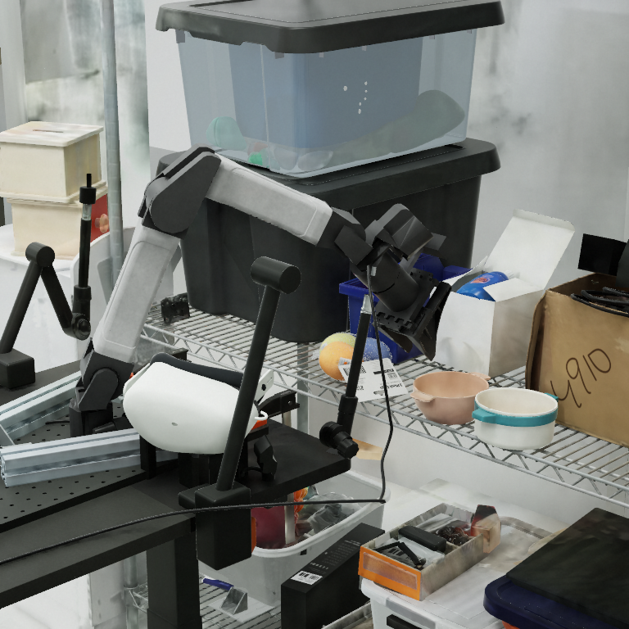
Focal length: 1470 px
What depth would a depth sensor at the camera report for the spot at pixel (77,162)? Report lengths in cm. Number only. 286
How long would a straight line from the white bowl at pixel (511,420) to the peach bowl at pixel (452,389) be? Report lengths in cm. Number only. 22
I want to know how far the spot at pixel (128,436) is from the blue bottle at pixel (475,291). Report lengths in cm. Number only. 72
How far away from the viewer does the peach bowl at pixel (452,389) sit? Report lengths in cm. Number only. 237
